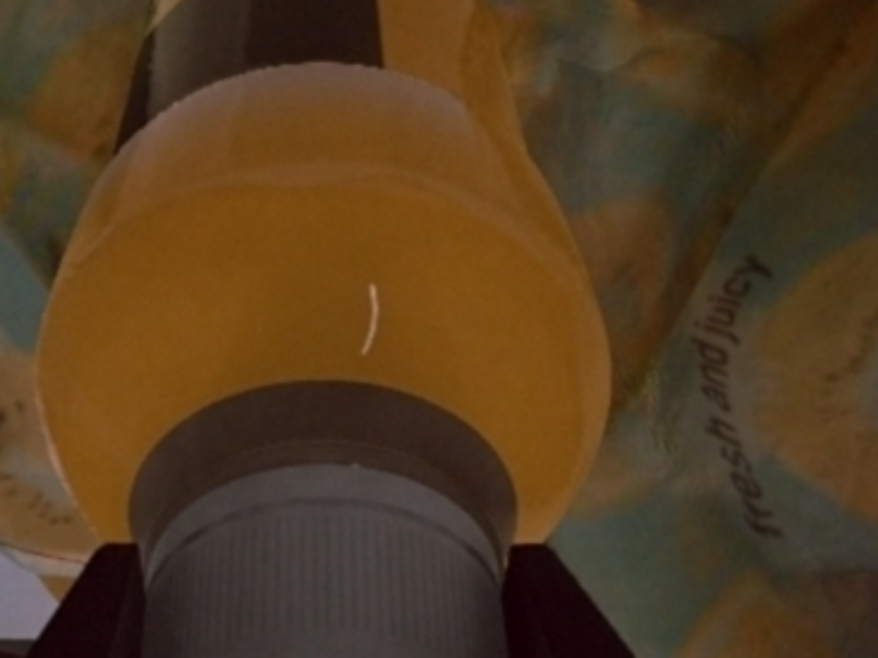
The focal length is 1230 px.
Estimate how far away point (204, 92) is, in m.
0.128
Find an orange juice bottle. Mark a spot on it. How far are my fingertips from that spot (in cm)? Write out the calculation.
Where the fingertips would meet: at (323, 590), depth ≈ 10.4 cm
Orange juice bottle: at (281, 276), depth ≈ 10.6 cm
Forward = object depth − fingertip depth = 10.6 − 10.4 = 0.2 cm
Right of the fingertips ≈ -0.4 cm
Down from the fingertips ≈ -2.7 cm
Straight-line distance = √(forward² + right² + down²) = √(0.2² + (-0.4)² + (-2.7)²) = 2.7 cm
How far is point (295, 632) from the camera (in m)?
0.088
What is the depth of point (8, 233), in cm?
18.4
